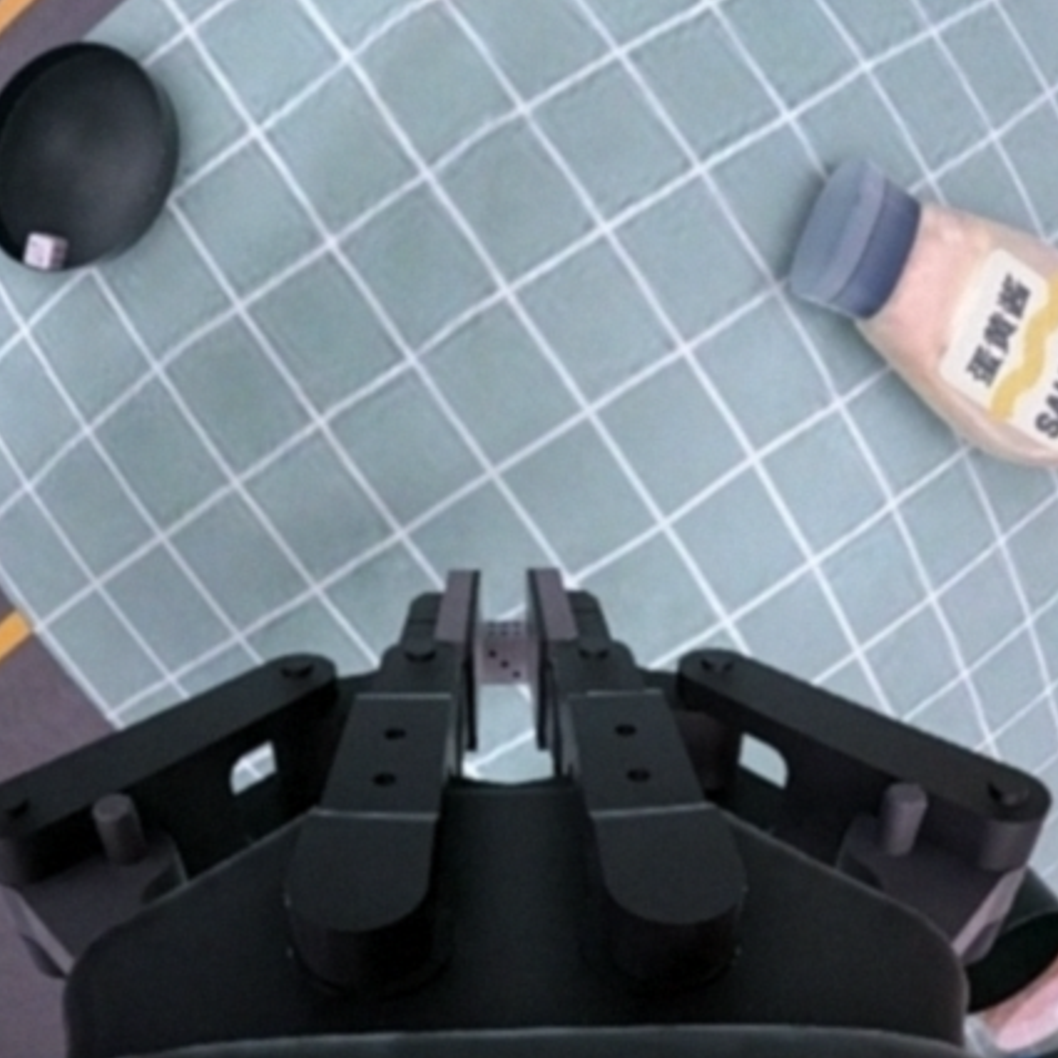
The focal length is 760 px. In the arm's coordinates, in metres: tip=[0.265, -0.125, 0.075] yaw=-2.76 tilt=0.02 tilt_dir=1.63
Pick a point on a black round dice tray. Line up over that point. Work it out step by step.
Black round dice tray: at (60, 123)
Going straight down, the gripper lands at: (503, 485)
Error right in the image ≈ -0.159 m
Error up in the image ≈ 0.137 m
Image right, in the arm's axes = (cos(yaw), sin(yaw)) = (cos(-2.76), sin(-2.76)) = (-0.928, -0.372)
Image up, in the arm's axes = (-sin(yaw), cos(yaw)) = (0.372, -0.928)
Move = error right * image right + error up * image up = -0.159 * (-0.928, -0.372) + 0.137 * (0.372, -0.928) = (0.199, -0.068) m
New position = tip + move = (0.265, -0.125) + (0.199, -0.068) = (0.464, -0.193) m
Length of the move = sqrt(0.199^2 + (-0.068)^2) = 0.210 m
Lined up to begin with (within 0.02 m)? 0.210 >= 0.02, so no
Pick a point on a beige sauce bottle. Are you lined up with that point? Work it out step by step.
Beige sauce bottle: at (959, 292)
Going straight down, the gripper lands at: (503, 485)
Error right in the image ≈ 0.145 m
Error up in the image ≈ 0.070 m
Image right, in the arm's axes = (cos(yaw), sin(yaw)) = (cos(-2.76), sin(-2.76)) = (-0.928, -0.372)
Image up, in the arm's axes = (-sin(yaw), cos(yaw)) = (0.372, -0.928)
Move = error right * image right + error up * image up = 0.145 * (-0.928, -0.372) + 0.070 * (0.372, -0.928) = (-0.109, -0.119) m
New position = tip + move = (0.265, -0.125) + (-0.109, -0.119) = (0.156, -0.244) m
Length of the move = sqrt((-0.109)^2 + (-0.119)^2) = 0.161 m
Lined up (within 0.02 m)? 0.161 >= 0.02, so no
